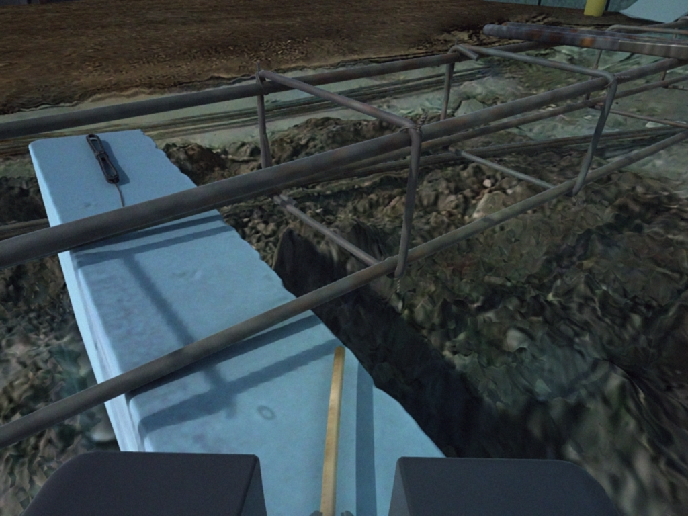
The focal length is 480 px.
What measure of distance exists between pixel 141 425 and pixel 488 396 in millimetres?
295

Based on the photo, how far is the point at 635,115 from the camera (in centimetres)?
54.5

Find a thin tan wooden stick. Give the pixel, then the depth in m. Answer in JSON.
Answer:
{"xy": [328, 465], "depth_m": 0.165}

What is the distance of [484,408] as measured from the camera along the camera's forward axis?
39.9cm

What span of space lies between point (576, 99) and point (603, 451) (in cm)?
140.7

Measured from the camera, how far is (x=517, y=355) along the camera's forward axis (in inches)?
17.76

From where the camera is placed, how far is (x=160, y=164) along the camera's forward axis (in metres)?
0.402

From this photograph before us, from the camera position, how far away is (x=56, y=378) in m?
0.433

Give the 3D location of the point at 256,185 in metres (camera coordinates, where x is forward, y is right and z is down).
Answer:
(0.189, -0.034, -0.029)

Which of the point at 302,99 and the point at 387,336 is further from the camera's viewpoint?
the point at 302,99

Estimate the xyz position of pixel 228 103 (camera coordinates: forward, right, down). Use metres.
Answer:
(1.424, -0.344, -0.458)

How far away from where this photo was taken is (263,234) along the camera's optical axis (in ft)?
2.344

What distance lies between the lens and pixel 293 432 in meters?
0.192

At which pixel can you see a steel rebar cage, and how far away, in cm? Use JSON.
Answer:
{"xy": [61, 237], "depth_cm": 15.4}

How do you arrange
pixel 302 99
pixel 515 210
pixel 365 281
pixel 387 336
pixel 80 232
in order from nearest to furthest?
pixel 80 232
pixel 365 281
pixel 515 210
pixel 387 336
pixel 302 99

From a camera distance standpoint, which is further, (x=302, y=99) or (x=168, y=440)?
(x=302, y=99)

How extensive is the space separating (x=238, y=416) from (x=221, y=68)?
175.7cm

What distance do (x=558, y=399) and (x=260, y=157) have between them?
768 millimetres

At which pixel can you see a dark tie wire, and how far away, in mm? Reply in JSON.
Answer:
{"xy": [90, 143], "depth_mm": 415}

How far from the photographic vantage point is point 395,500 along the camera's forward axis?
0.049 meters
